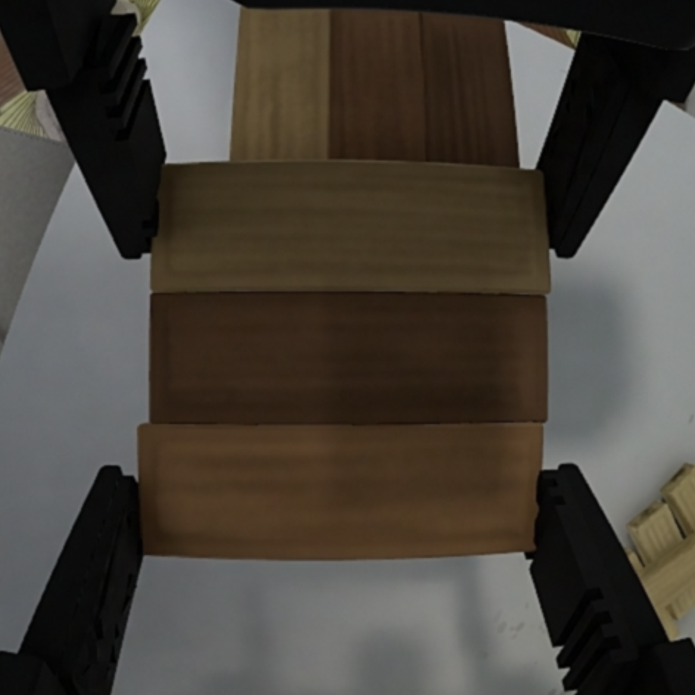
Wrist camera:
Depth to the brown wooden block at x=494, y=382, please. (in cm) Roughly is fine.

That's 9cm.

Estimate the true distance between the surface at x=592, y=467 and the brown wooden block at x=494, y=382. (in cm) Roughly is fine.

My estimate is 14cm.

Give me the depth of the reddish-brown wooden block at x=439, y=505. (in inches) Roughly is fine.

4in from the camera.

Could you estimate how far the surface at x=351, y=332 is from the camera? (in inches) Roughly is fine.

Depth: 4in.

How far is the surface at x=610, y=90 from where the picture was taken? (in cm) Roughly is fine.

The surface at x=610, y=90 sits about 7cm away.

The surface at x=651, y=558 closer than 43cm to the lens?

Yes.

